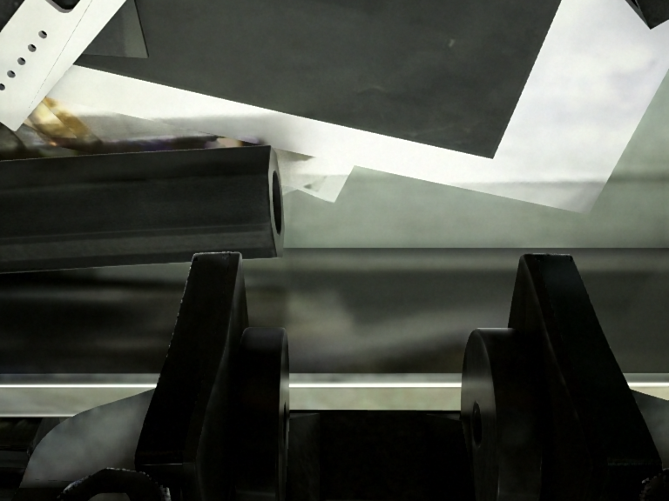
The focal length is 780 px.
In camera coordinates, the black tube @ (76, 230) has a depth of 260 millimeters.
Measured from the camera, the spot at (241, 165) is 262 millimeters away.
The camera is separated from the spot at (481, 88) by 265 millimeters.
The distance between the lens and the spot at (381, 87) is 264 millimeters.
